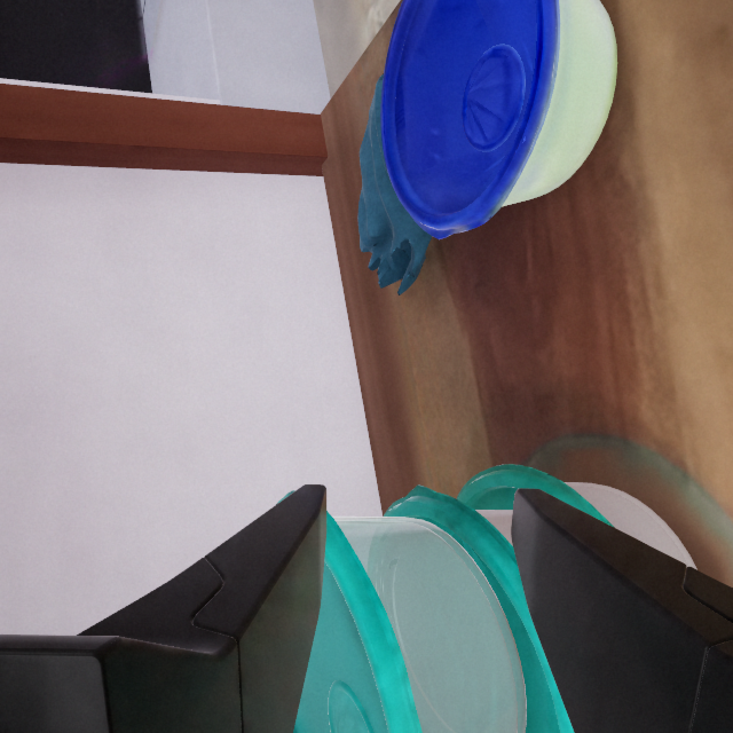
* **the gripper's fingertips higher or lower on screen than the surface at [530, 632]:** Higher.
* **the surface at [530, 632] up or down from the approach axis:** Down.
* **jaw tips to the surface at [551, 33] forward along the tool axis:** 16 cm.
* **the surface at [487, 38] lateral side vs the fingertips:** Right.
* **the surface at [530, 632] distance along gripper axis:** 7 cm.
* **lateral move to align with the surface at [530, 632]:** Right 5 cm.
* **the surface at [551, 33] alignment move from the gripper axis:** Right 6 cm, up 12 cm.
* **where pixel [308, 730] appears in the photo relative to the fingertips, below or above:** Below.
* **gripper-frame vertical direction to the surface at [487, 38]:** Up.
